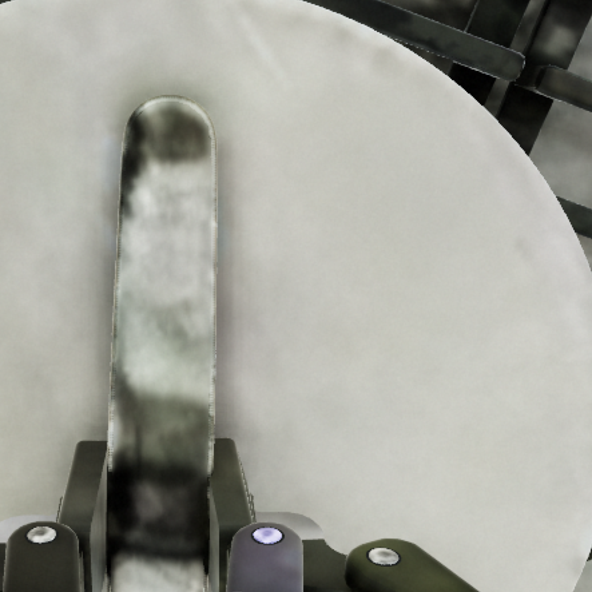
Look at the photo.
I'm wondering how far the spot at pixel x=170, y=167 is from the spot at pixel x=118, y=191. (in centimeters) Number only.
1.3
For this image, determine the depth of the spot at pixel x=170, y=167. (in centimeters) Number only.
20.5
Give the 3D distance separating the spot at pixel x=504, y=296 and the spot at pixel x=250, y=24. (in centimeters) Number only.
7.7
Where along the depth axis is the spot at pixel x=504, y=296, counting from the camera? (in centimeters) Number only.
22.4
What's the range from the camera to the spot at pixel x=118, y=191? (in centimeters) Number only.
21.0
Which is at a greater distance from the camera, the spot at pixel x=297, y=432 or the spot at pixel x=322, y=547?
spot at pixel x=297, y=432
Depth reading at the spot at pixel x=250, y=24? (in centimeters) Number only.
20.6
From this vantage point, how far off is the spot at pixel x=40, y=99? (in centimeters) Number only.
20.4
